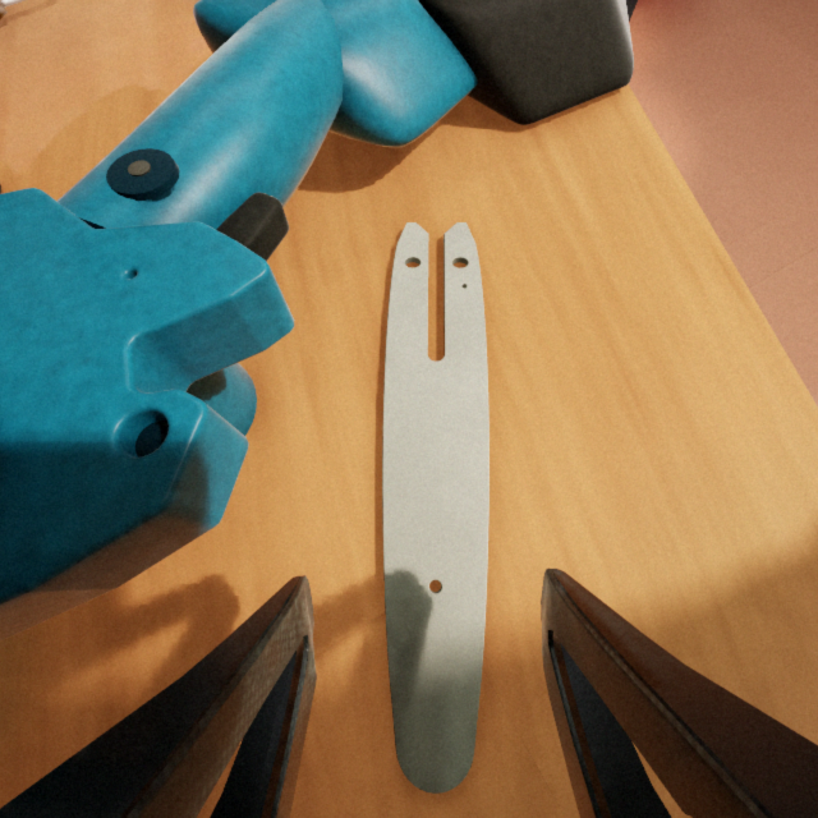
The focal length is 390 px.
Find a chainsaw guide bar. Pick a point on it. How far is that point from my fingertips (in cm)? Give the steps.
Where the fingertips would meet: at (423, 599), depth: about 9.1 cm
Chainsaw guide bar: at (446, 515), depth: about 13.4 cm
Forward = object depth - fingertip depth = 13.4 - 9.1 = 4.3 cm
Right of the fingertips: about 0.9 cm
Down from the fingertips: about -0.7 cm
Straight-line distance = sqrt(forward^2 + right^2 + down^2) = sqrt(4.3^2 + 0.9^2 + (-0.7)^2) = 4.4 cm
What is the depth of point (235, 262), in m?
0.077
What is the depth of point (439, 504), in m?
0.135
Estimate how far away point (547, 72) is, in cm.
17.9
